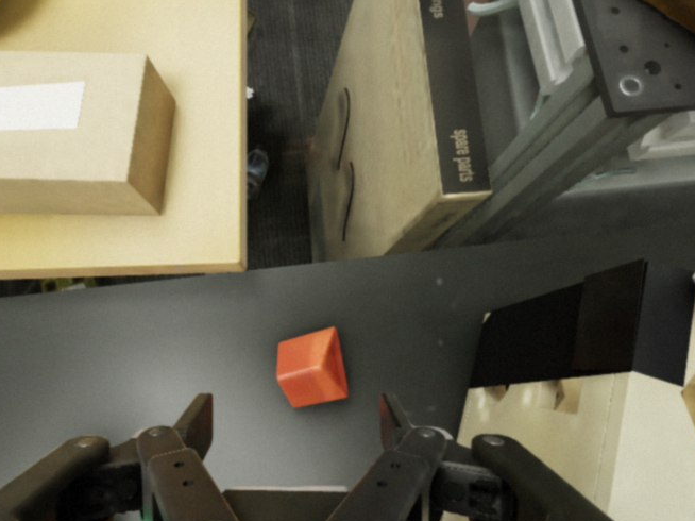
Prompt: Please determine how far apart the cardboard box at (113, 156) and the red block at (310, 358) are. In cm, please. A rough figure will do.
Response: roughly 17 cm

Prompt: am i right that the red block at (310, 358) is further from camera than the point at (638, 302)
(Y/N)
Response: Y

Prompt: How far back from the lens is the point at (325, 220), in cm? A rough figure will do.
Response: Estimated at 88 cm.

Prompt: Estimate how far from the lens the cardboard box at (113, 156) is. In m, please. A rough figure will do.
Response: The cardboard box at (113, 156) sits about 0.23 m away.

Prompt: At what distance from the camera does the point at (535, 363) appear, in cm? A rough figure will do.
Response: The point at (535, 363) sits about 20 cm away.

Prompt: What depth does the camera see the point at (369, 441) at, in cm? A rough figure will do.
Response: About 26 cm from the camera.

